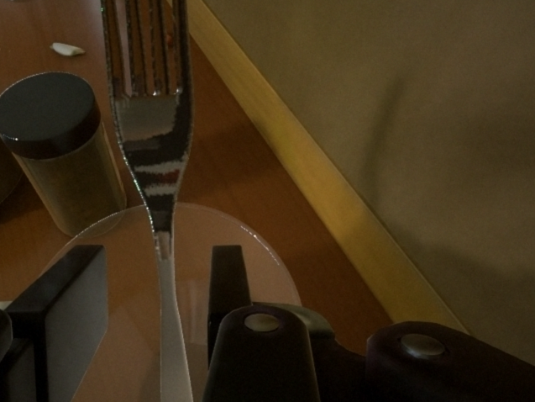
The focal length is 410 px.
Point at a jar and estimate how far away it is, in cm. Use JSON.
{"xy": [95, 179], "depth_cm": 20.3}
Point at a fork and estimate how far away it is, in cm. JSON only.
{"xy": [147, 124], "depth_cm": 11.3}
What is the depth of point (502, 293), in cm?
14.5
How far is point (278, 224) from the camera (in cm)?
24.2
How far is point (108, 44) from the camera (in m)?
0.098
